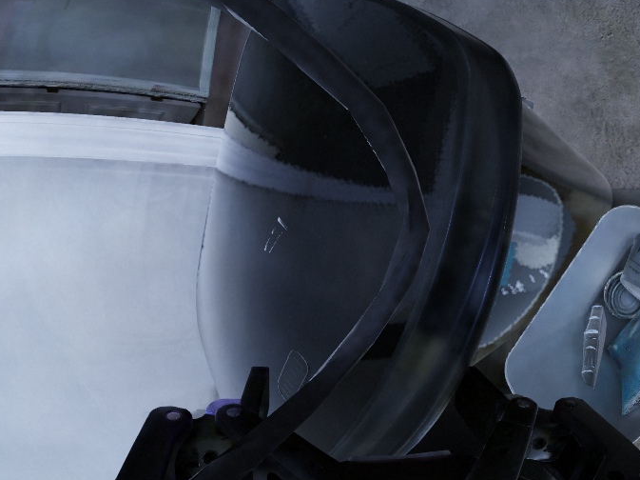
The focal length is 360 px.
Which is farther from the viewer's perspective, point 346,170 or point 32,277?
point 32,277

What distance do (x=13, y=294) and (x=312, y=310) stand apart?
46.6 cm

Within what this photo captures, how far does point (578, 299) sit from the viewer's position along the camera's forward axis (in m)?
0.44

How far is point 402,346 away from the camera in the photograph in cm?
13.6

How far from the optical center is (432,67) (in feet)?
0.40

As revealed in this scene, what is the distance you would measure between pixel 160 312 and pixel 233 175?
351mm

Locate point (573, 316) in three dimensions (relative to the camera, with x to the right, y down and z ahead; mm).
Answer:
(423, 127, 488)

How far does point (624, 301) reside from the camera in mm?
454

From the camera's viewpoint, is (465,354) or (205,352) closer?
(465,354)

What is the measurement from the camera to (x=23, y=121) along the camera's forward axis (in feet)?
1.14

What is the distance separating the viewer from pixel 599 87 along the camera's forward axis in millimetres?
492

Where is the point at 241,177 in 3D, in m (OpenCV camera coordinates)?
(-0.052, -0.041, 0.233)

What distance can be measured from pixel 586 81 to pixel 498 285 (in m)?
0.67

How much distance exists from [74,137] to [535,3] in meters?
0.90

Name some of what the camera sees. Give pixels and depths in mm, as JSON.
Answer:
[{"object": "clear plastic trash", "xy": [594, 342], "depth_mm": 436}]

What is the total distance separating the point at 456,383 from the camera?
0.14m

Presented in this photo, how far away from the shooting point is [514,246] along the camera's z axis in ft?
0.63

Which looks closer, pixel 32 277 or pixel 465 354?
pixel 465 354
